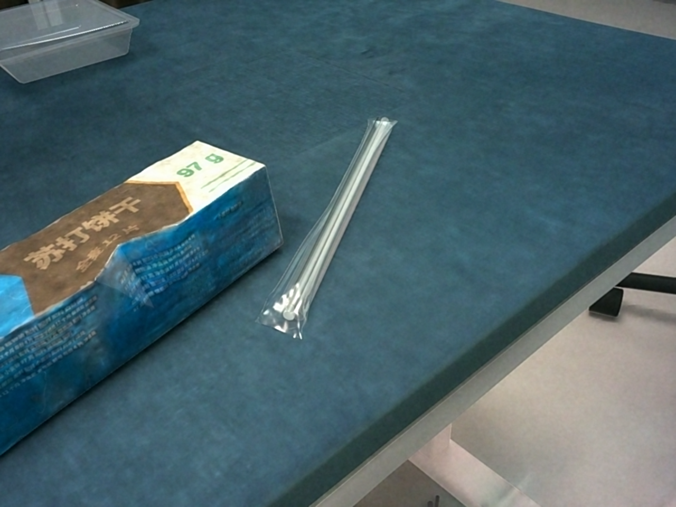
Operator: What's the range from the camera to the clear wrapped plastic tube near (291, 316)?
1: 285 millimetres
2: 169 millimetres
3: 480 millimetres
4: 809 millimetres
Robot: 1
Operator: What distance is the cracker box near (199, 197) from the camera at?
1: 591 millimetres
2: 146 millimetres
3: 73 millimetres
4: 294 millimetres
Robot: 4
Operator: How far does the point at (153, 410) lie from the point of view of this shot?
1: 122 millimetres
2: 259 millimetres
3: 84 millimetres
4: 178 millimetres
Robot: 2
Operator: Does the point at (217, 299) lie beyond 620 millimetres of the camera?
1: No
2: Yes
Robot: 1
Operator: Report the depth value at the point at (367, 448).
1: 121 millimetres
2: 259 millimetres
Robot: 2
Operator: depth of the point at (311, 84)
1: 517 millimetres
2: 309 millimetres
Robot: 1
